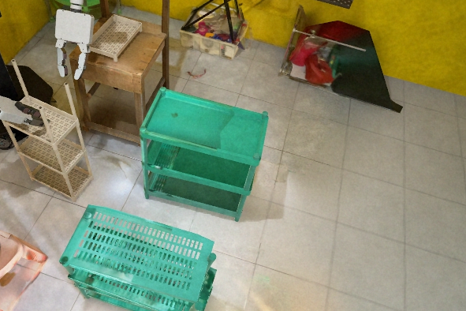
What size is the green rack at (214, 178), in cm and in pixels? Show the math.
Real size ≈ 57.7 cm
Opposite edges: (140, 139), (256, 167)
Size in the image = sqrt((256 - 140)^2 + (167 - 139)^2) = 119 px
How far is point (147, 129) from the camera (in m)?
1.938
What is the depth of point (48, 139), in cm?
192.7
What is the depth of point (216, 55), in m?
3.231
